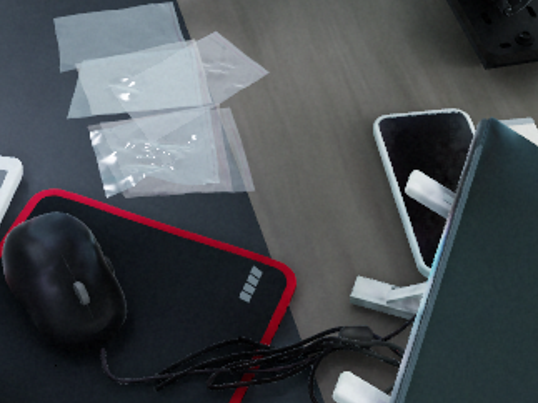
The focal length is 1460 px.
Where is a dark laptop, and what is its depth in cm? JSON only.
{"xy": [537, 340], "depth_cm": 88.5}
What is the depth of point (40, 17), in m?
1.20
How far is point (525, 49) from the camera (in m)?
1.18
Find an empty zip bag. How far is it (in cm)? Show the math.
Location: (110, 155)
Edge pixels: (98, 163), (214, 144)
Size in the image = sqrt((214 - 98)^2 + (163 - 144)^2) = 118 px
True size: about 8.8 cm
Depth = focal length * true size / size in the image = 1460 * 8.8 / 118 = 108.9 cm
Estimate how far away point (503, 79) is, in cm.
118.5
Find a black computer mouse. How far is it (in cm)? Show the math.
Location: (45, 282)
Edge pixels: (25, 221), (103, 342)
Size in the image = sqrt((103 - 25)^2 + (342 - 221)^2) = 144 px
True size: about 10.2 cm
Depth = focal length * true size / size in the image = 1460 * 10.2 / 144 = 103.4 cm
